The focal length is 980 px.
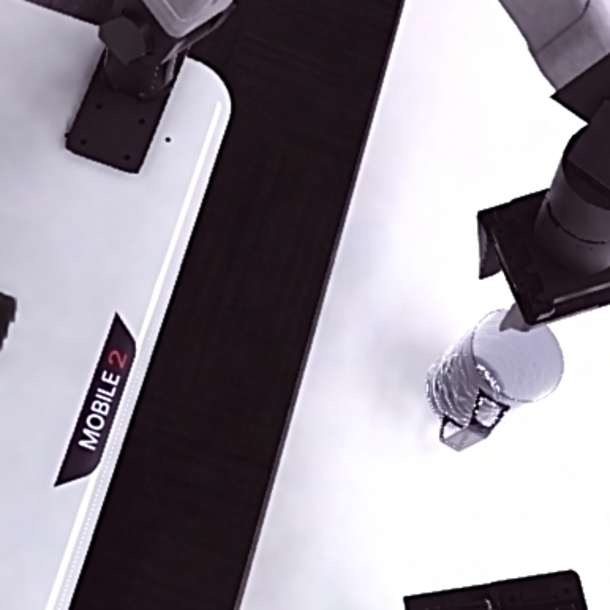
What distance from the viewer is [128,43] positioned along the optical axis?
2.546 ft

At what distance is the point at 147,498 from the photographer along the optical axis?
58.76 inches

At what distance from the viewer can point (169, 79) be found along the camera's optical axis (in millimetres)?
870

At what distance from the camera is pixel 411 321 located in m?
0.864

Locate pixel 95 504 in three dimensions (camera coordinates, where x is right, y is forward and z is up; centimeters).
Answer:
(-15.7, 73.8, -14.9)

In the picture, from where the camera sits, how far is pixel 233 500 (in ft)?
5.009

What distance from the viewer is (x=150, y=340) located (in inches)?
31.55

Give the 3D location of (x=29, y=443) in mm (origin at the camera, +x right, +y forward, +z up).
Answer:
(-207, 734, -103)

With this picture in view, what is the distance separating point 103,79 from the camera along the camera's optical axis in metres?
0.862

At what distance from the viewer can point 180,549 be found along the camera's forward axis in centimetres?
147.8

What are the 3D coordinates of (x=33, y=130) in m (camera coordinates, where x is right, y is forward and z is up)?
(-0.236, 0.838, 0.152)

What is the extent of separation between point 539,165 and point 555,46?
480mm

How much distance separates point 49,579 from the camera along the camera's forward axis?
70.4 cm

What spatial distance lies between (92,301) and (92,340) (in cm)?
3.4
